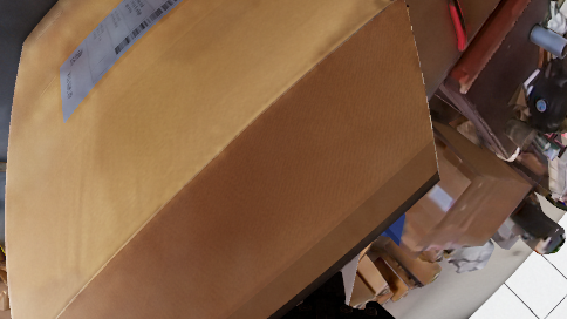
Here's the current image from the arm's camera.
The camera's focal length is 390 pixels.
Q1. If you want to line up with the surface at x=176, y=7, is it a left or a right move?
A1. Left.

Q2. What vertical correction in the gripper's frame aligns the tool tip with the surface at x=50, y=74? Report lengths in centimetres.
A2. Up 9.0 centimetres.

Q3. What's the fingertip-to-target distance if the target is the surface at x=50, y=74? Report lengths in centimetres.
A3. About 23.2 centimetres.

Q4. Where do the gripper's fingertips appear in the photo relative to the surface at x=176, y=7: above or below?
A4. Below.

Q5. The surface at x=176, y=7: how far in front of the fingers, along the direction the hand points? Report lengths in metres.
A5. About 0.049 metres.

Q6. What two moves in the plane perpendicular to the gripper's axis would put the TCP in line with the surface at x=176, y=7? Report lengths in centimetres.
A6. Left 7.3 centimetres, then up 12.3 centimetres.

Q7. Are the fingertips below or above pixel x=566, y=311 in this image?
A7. Above.

